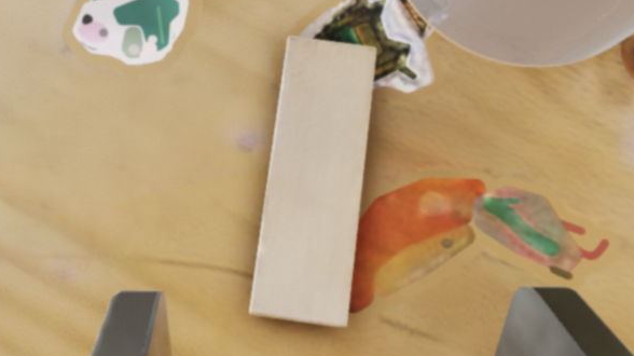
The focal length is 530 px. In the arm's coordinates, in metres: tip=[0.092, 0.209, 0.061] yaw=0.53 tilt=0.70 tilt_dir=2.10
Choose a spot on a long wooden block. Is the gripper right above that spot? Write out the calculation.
Long wooden block: at (328, 120)
Spot straight below the gripper: (295, 327)
Gap right in the image ≈ 0.008 m
Gap up in the image ≈ 0.053 m
Image right, in the arm's axes = (cos(yaw), sin(yaw)) = (cos(0.53), sin(0.53)) = (0.863, 0.506)
Image up, in the arm's axes = (-sin(yaw), cos(yaw)) = (-0.506, 0.863)
Move = gap right * image right + gap up * image up = 0.008 * (0.863, 0.506) + 0.053 * (-0.506, 0.863) = (-0.020, 0.050) m
New position = tip + move = (0.092, 0.209) + (-0.020, 0.050) = (0.072, 0.259) m
Length of the move = sqrt((-0.020)^2 + 0.050^2) = 0.054 m
Lined up (within 0.02 m)? 0.054 >= 0.02, so no
